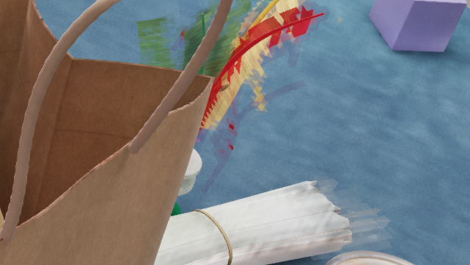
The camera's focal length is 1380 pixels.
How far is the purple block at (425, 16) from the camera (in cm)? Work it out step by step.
True span ≈ 7.7 cm
Endpoints: (368, 16), (460, 16)
Span in pixels = 460 - 368 = 92 px
Depth = focal length * true span / span in pixels = 1380 * 7.7 / 92 = 115.5 cm
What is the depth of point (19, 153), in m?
0.382
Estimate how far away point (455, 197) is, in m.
0.994
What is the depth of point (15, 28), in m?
0.548
